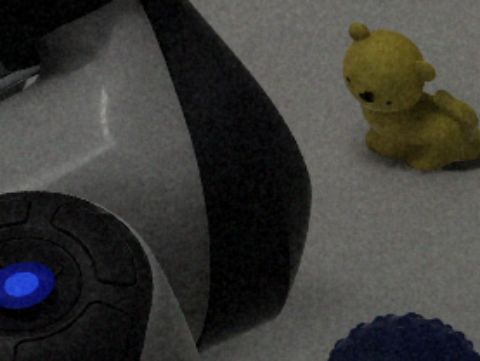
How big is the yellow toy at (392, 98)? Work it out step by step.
True span: about 8.5 cm
Edges: (347, 48), (451, 163)
Span in the image = sqrt((451 - 347)^2 + (163 - 48)^2) = 155 px
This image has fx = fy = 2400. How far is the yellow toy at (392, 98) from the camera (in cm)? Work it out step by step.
Distance = focal length * true span / span in the image = 2400 * 8.5 / 155 = 131.6 cm
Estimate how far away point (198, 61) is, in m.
0.722
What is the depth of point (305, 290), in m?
1.235
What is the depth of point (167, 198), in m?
0.711
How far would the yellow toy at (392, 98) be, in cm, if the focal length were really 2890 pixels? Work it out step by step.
Distance = focal length * true span / span in the image = 2890 * 8.5 / 155 = 158.5 cm
